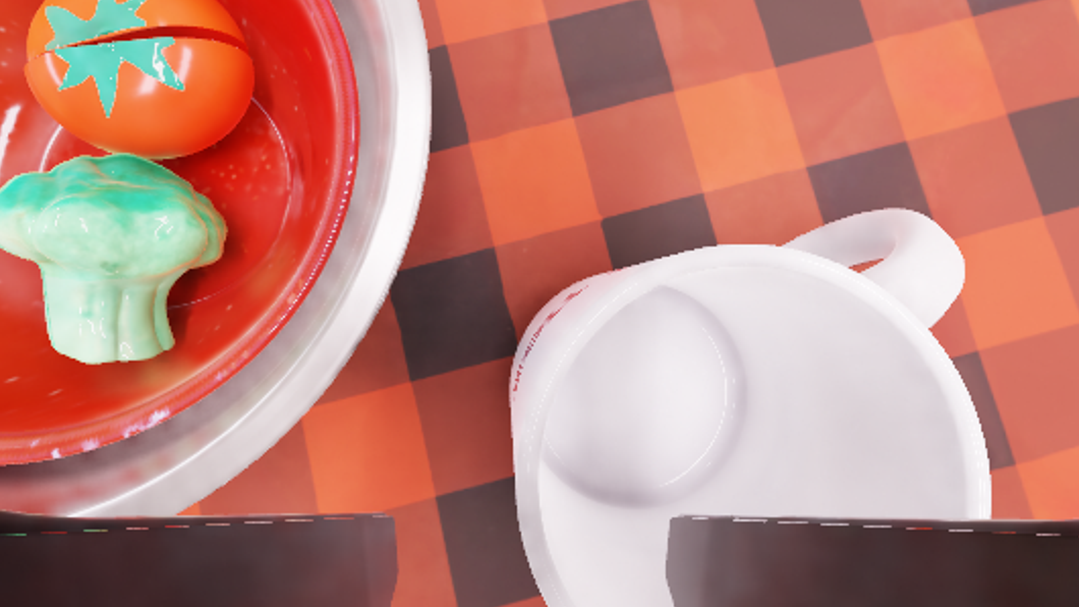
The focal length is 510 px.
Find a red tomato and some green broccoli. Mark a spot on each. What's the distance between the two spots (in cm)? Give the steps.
Red tomato: at (143, 104), depth ≈ 14.8 cm
Green broccoli: at (92, 245), depth ≈ 13.2 cm
Gap across the image ≈ 4.1 cm
Depth gap = 14.8 − 13.2 = 1.6 cm
Distance = √(gap across the image² + depth gap²) = √(4.1² + 1.6²) = 4.4 cm
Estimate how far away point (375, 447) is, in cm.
18.1
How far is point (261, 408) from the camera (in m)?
0.109
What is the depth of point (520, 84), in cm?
19.6
